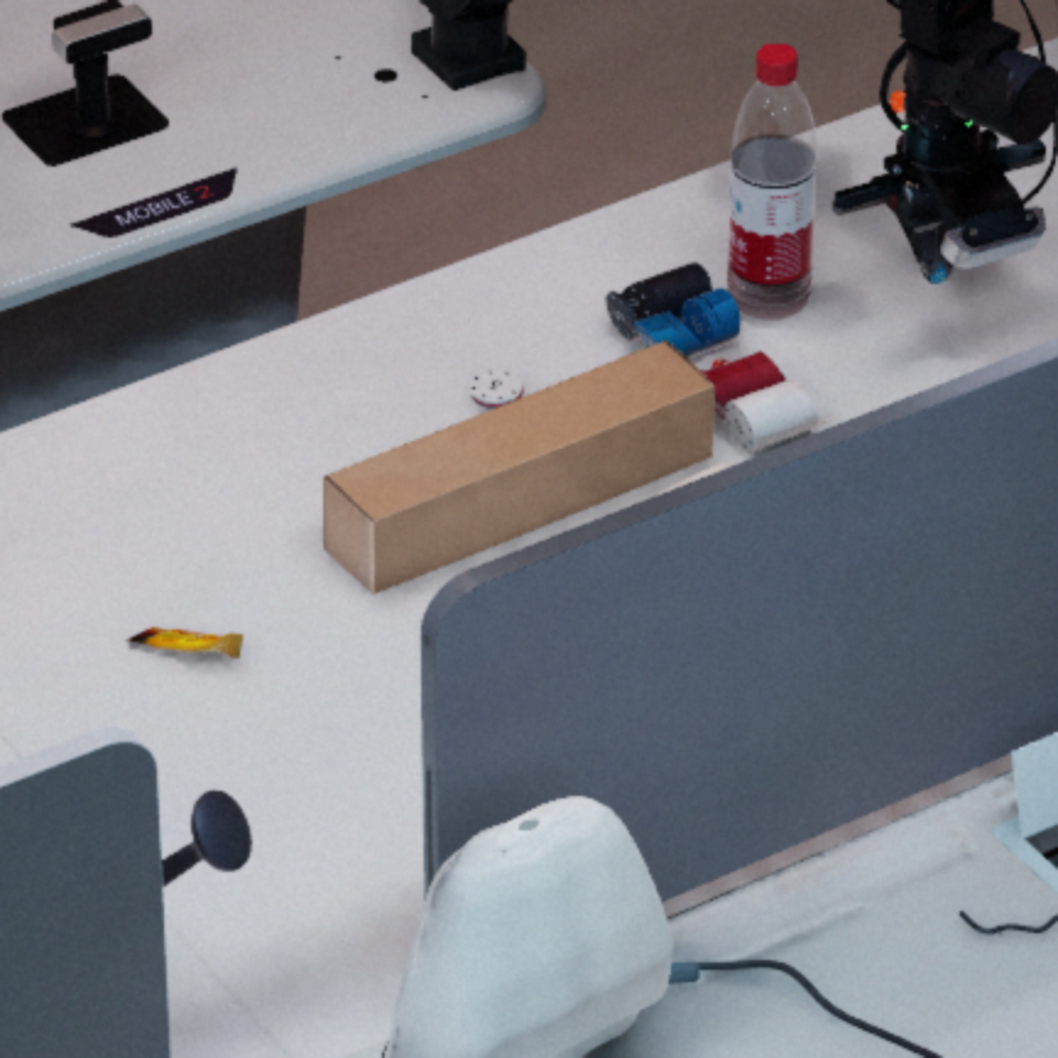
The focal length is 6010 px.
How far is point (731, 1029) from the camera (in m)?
3.879
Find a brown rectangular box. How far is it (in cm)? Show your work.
Pixel: (591, 434)
Edges: (323, 545), (714, 389)
Apparent span = √((714 - 323)² + (545 - 389)²) = 421 px
True span ≈ 30.7 cm
Distance from the camera = focal length · true span / apparent span = 6010 · 30.7 / 421 = 438.3 cm
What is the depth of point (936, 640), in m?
3.954
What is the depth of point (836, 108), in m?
6.049
